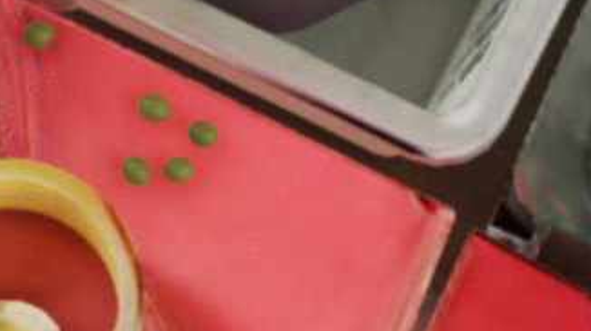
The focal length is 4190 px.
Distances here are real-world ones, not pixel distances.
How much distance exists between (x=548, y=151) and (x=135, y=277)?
0.481 feet

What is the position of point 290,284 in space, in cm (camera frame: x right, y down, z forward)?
(-0.2, 4.1, 143.3)

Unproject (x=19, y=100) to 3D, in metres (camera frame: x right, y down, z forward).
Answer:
(-0.095, -0.022, 1.443)

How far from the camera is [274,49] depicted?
1.514 meters

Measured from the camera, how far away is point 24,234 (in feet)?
4.700

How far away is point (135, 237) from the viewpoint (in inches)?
56.46

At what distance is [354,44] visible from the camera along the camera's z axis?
1.681 metres

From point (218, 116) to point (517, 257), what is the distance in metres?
0.114

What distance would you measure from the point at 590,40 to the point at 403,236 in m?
0.093

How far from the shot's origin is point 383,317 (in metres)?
1.432

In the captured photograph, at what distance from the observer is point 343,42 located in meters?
1.681

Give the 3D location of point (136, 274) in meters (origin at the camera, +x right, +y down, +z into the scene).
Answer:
(-0.052, 0.036, 1.384)

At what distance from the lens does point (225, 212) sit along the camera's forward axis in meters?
1.438

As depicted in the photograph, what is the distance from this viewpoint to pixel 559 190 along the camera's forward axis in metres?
1.408

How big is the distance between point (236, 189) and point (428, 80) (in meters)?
0.254

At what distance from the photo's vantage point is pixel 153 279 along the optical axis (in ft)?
4.696
